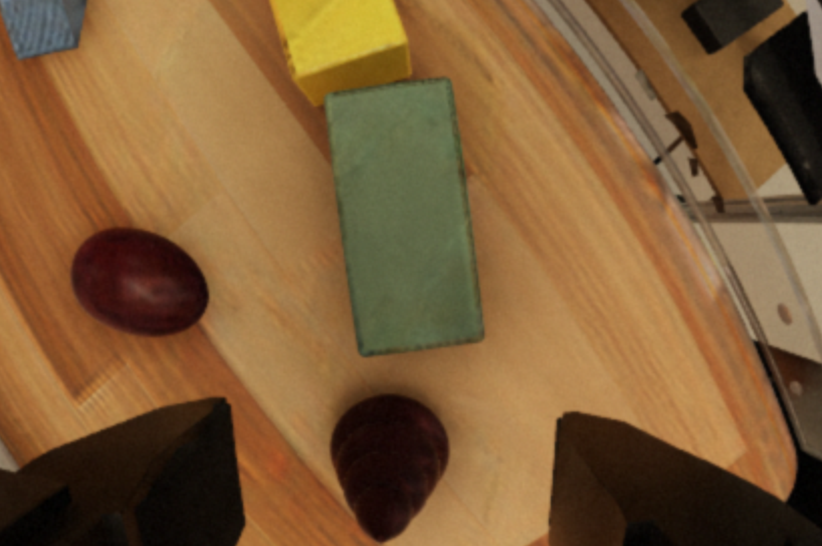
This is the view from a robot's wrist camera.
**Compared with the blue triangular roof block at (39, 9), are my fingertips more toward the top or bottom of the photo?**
bottom

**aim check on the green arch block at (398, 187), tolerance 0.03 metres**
no

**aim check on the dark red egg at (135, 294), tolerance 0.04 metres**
no

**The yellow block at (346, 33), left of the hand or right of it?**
left

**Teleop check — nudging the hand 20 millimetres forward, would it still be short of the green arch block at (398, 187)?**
yes

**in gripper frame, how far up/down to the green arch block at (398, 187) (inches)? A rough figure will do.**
up 2

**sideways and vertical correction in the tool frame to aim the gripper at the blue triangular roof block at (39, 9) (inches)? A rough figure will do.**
left 5, then up 5

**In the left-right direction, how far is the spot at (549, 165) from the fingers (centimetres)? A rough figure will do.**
right 4

